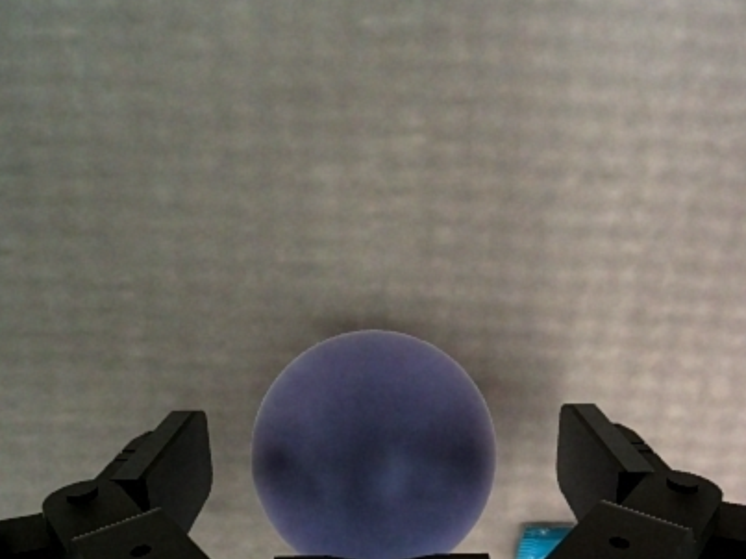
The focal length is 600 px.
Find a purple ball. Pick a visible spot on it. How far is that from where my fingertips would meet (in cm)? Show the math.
Where the fingertips would meet: at (383, 434), depth ≈ 15.3 cm
Purple ball: at (332, 454), depth ≈ 12.9 cm
Forward = object depth - fingertip depth = 12.9 - 15.3 = -2.4 cm
Right of the fingertips ≈ -1.1 cm
Down from the fingertips ≈ 0.1 cm
Straight-line distance = √(forward² + right² + down²) = √((-2.4)² + (-1.1)² + 0.1²) = 2.6 cm
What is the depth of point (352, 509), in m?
0.129
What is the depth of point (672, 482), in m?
0.099
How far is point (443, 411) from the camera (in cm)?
13.5
